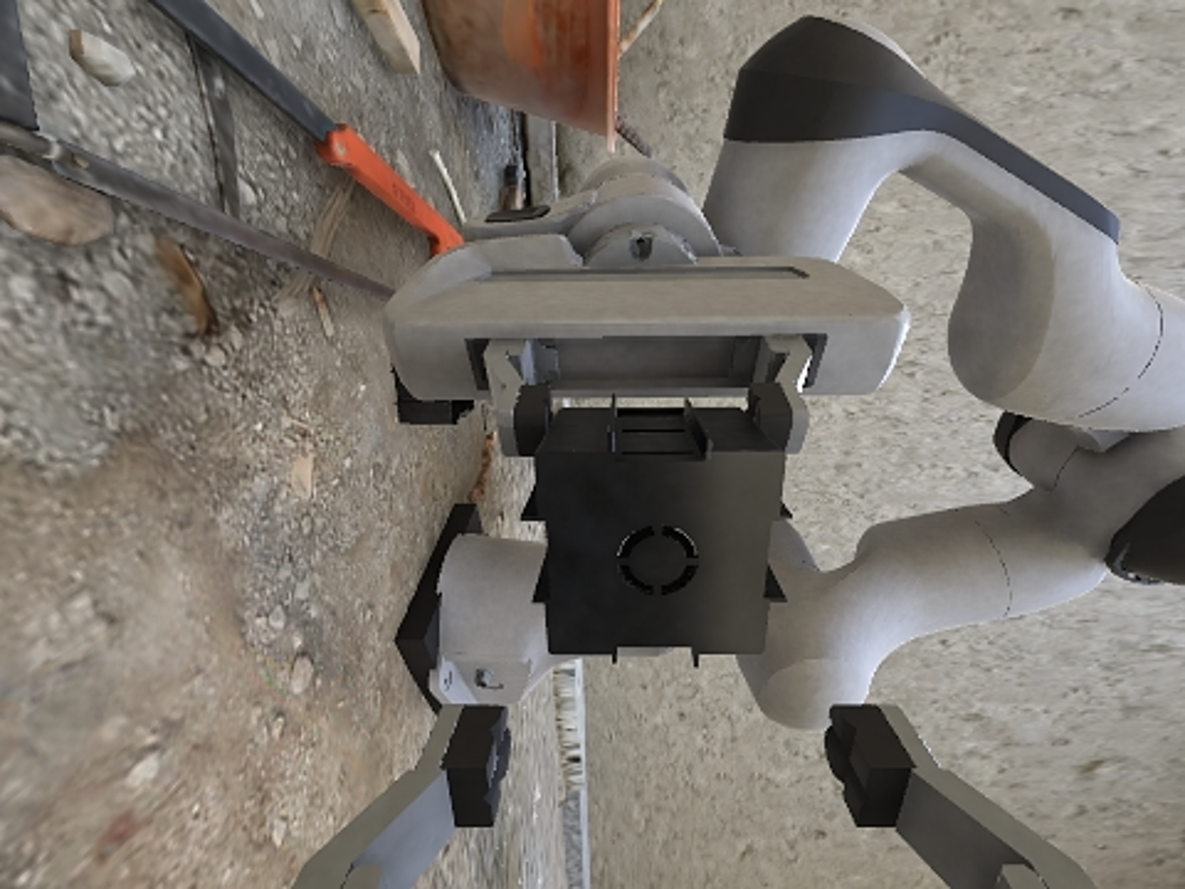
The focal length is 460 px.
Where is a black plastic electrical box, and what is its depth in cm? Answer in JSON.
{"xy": [608, 492], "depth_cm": 11.9}
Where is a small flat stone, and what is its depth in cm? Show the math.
Pixel: (60, 211)
Edge pixels: (15, 229), (41, 168)
Size in pixels = sqrt((41 - 15)^2 + (229 - 168)^2) = 66 px
Real size ≈ 2.2 cm
Depth = focal length * real size / size in pixels = 460 * 2.2 / 66 = 15.3 cm
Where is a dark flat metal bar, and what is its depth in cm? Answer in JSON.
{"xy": [228, 181], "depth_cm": 22.1}
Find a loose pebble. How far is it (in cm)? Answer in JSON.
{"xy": [102, 58], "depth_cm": 16.4}
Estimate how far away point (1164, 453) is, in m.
0.351
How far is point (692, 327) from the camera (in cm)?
16.6
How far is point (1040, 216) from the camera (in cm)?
26.8
